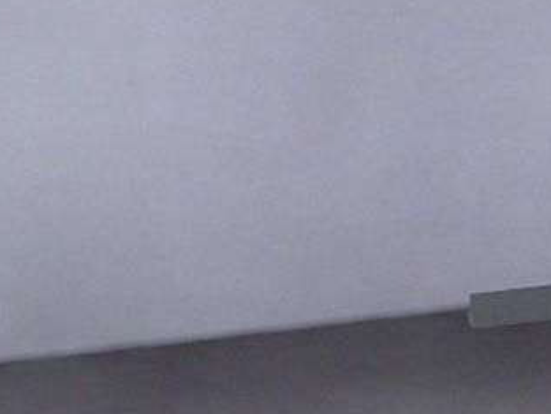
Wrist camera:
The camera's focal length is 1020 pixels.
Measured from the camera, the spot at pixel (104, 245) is 187 millimetres away.
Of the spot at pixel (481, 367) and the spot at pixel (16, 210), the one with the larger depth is the spot at pixel (481, 367).
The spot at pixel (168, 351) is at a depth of 250 millimetres.
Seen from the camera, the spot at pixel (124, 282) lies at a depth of 188 millimetres.
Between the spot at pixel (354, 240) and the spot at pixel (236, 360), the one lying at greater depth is the spot at pixel (236, 360).
